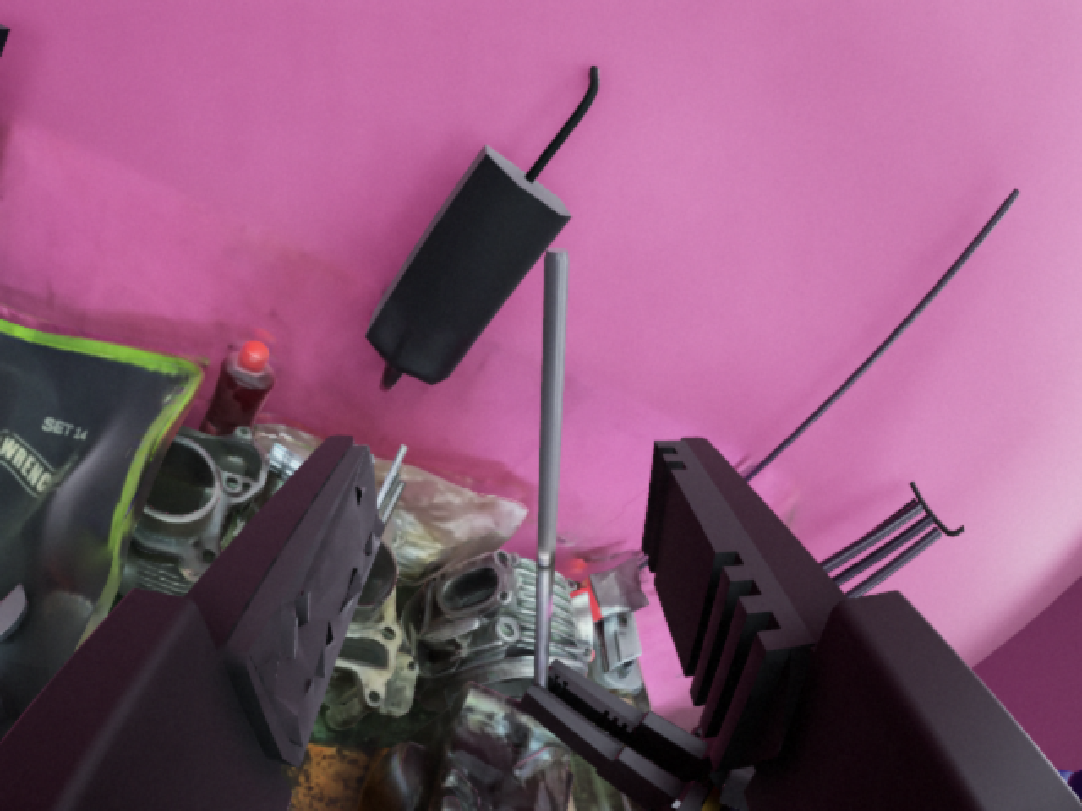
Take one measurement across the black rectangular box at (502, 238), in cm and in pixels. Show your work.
Actual span ≈ 6.1 cm
Edge pixels: (448, 197), (534, 263)
Span in pixels = √((534 - 448)² + (263 - 197)²) = 108 px
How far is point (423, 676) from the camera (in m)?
0.318
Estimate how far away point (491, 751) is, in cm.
24.6
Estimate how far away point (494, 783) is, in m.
0.231
